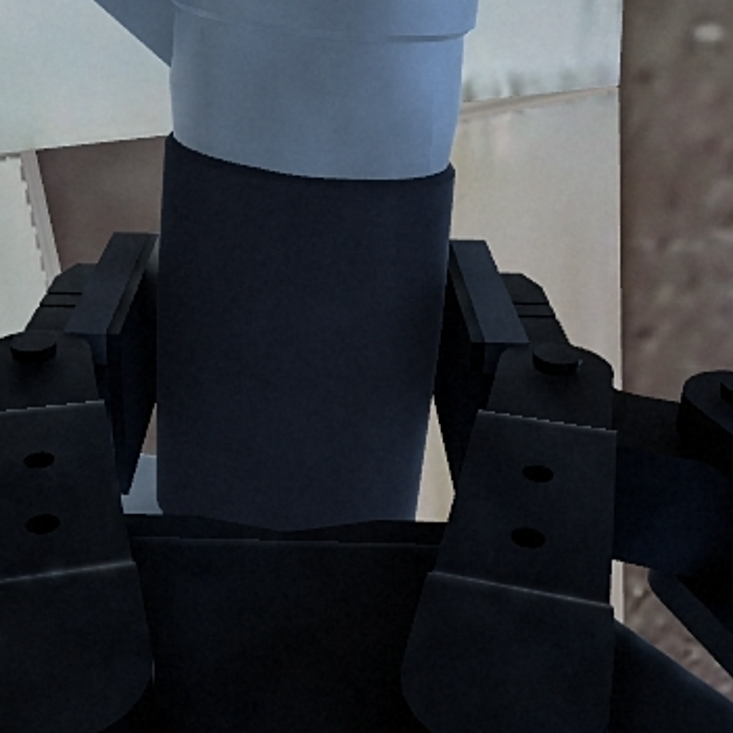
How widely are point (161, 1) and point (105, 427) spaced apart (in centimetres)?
6.0

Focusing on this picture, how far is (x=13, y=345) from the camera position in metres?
0.112

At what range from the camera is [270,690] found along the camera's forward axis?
7.4 cm

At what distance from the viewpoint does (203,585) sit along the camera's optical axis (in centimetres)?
8.3

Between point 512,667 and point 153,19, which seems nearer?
point 512,667

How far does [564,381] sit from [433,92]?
0.123 ft

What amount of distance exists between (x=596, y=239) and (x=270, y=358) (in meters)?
0.174

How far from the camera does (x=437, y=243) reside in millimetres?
137

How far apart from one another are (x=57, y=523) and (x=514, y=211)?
0.221 m

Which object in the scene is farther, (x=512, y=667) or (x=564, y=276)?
(x=564, y=276)

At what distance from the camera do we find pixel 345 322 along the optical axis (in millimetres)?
134

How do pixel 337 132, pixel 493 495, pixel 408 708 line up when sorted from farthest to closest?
pixel 337 132, pixel 493 495, pixel 408 708

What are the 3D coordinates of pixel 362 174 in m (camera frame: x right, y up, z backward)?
(-0.001, 0.023, -0.127)

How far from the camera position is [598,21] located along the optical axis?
264mm

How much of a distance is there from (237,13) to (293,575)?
0.208 feet

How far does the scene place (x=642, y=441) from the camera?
11.4cm

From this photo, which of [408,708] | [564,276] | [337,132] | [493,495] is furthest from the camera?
[564,276]

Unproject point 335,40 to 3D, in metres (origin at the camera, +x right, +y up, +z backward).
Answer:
(-0.003, 0.036, -0.116)

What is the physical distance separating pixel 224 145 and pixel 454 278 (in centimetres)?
3.5

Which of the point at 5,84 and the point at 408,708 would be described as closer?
the point at 408,708

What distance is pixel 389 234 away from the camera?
0.429 feet

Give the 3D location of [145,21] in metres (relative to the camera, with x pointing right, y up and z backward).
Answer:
(-0.027, 0.042, -0.128)

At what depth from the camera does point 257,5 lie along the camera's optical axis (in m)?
0.114
